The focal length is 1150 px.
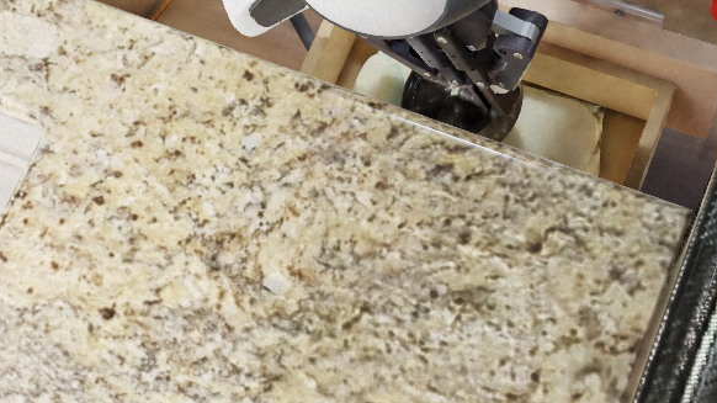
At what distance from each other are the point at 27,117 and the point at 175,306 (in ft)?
0.56

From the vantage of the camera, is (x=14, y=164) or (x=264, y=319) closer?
(x=264, y=319)

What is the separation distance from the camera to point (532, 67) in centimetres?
82.7

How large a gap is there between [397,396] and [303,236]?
113 millimetres

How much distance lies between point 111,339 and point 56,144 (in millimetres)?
136

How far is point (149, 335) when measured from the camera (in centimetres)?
69.4

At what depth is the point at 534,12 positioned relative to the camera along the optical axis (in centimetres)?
65.2

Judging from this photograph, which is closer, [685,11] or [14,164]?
[14,164]

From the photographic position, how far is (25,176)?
0.74 meters

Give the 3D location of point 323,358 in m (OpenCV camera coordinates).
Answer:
(-0.021, 0.091, 0.674)

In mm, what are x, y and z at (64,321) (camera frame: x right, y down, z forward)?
(-179, 73, 704)

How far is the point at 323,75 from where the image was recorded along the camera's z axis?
84.4cm

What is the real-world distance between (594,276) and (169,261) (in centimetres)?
25.6

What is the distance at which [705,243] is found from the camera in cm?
60.7

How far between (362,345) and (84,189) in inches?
8.11

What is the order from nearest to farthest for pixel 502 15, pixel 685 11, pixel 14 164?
1. pixel 502 15
2. pixel 14 164
3. pixel 685 11

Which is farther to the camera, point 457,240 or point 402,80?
point 402,80

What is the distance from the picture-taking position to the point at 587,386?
648 millimetres

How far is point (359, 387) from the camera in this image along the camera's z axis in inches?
26.22

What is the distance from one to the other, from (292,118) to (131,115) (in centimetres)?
10.6

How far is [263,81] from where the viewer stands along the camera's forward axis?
735 mm

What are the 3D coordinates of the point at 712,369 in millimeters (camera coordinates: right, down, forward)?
(184, 87, 595)

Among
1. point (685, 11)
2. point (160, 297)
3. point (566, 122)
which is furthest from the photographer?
point (685, 11)
